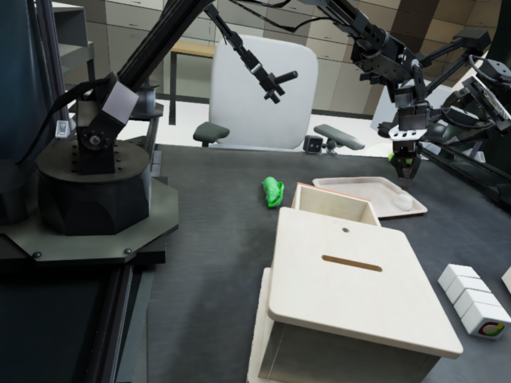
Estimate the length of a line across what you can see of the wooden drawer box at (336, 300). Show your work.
Physical span ≈ 20.5 cm
Edges: (261, 283), (452, 327)
Span in pixels = √((452 - 261)² + (327 - 283)²) = 196 px
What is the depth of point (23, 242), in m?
0.324
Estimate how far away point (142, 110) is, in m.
0.801
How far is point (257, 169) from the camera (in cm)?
67.8
